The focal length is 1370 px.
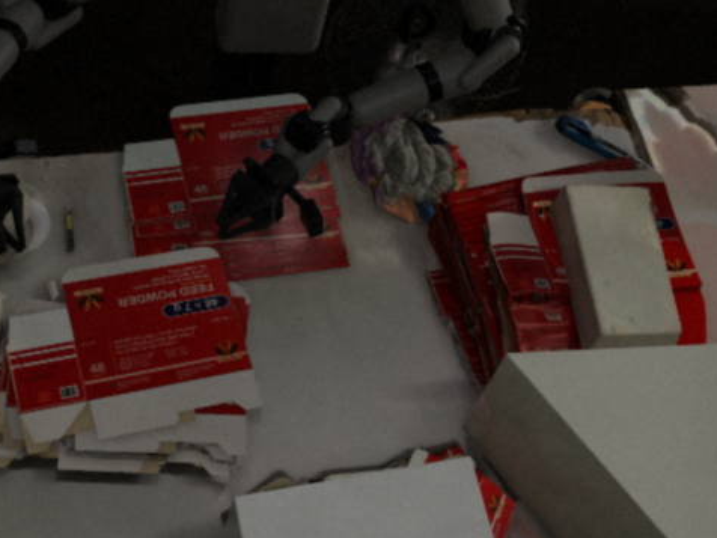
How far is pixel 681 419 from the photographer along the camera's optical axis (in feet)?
5.639

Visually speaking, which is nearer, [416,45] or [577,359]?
[577,359]

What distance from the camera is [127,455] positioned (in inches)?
72.23

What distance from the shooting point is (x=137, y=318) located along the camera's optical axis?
191.8cm

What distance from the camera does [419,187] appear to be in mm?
2212

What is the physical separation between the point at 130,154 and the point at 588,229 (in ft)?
2.346

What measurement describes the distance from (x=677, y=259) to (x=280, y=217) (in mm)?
596

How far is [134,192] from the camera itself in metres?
2.103

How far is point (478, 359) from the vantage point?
206.8cm

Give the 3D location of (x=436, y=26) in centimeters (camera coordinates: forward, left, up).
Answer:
(290.6, -16.5, 51.5)

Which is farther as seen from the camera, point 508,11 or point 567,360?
point 508,11

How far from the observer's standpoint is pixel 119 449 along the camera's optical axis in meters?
1.821

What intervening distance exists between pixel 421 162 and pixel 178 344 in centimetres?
55.6

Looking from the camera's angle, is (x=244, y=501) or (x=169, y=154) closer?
(x=244, y=501)

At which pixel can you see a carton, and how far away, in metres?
(57,452), 1.823 metres

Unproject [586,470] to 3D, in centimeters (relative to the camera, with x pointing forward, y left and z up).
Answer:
(172.1, -28.4, -25.1)

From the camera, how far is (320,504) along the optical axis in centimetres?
171.5

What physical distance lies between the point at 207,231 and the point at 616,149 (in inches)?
28.38
